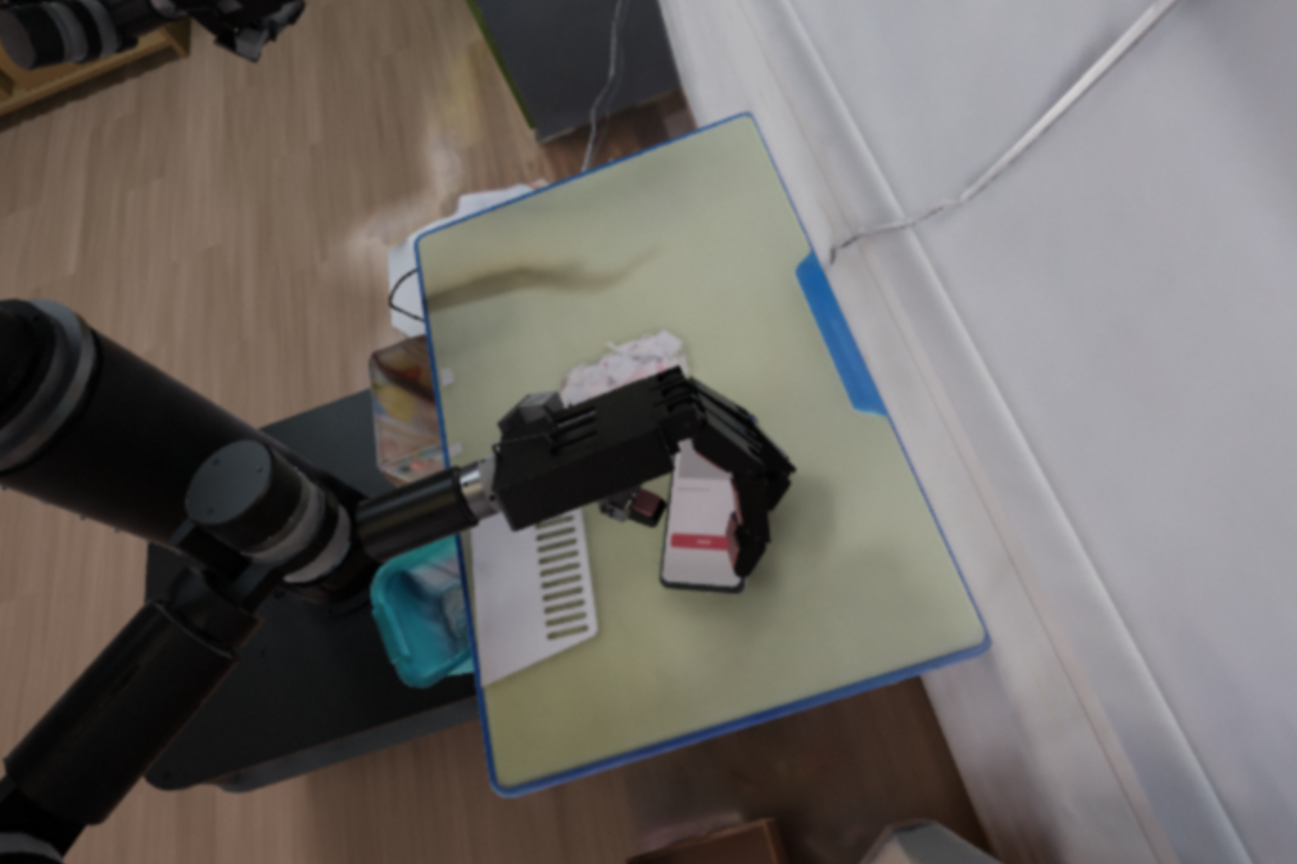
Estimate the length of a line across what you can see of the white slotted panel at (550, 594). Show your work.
True span: about 12.1 cm
Edge pixels: (474, 600), (593, 592)
Apparent span = sqrt((593 - 474)^2 + (600 - 592)^2) = 119 px
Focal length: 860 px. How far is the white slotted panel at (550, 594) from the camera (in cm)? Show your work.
Distance from the camera = focal length * true span / apparent span = 860 * 12.1 / 119 = 87.4 cm
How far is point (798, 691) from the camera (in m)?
0.729
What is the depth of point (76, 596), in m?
1.867
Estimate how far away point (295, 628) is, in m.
1.263
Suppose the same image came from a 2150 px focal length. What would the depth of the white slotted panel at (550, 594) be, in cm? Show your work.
Distance from the camera = focal length * true span / apparent span = 2150 * 12.1 / 119 = 218.6 cm
